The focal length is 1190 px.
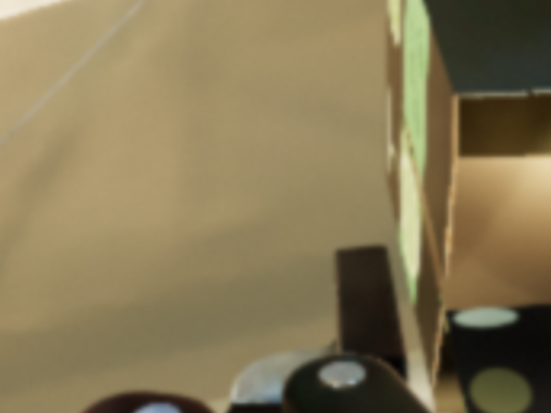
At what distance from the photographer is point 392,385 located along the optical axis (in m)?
0.115

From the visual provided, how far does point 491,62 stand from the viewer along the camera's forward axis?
0.269m

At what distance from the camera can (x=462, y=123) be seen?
34.3 cm

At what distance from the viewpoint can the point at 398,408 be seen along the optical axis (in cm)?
11.1

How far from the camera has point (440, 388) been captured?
33.3cm

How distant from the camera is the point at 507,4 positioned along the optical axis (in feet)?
0.949

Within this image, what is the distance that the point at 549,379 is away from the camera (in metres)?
0.266

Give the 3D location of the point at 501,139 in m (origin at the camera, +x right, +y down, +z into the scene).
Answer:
(0.065, -0.019, 0.337)

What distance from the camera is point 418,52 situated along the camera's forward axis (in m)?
0.307

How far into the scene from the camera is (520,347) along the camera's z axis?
0.274 meters
